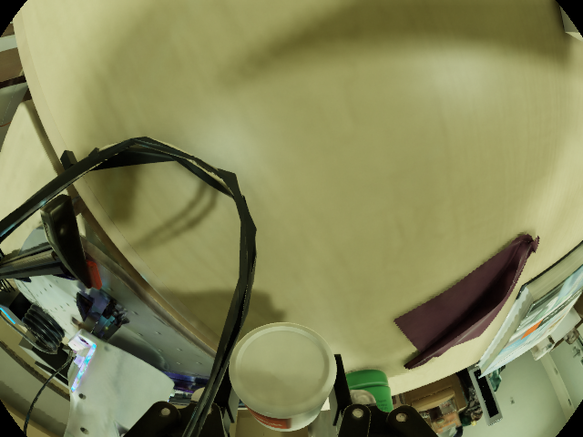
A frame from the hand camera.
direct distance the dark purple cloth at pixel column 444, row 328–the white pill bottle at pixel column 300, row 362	17.2 centimetres.
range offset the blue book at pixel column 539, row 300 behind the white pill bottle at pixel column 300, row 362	3.7 centimetres.
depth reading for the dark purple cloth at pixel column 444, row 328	17.9 centimetres.
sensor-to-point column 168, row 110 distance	8.8 centimetres.
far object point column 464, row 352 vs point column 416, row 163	Point column 464, row 352.
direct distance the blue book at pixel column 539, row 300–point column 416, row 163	22.1 centimetres.
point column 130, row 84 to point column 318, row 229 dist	11.9 centimetres.
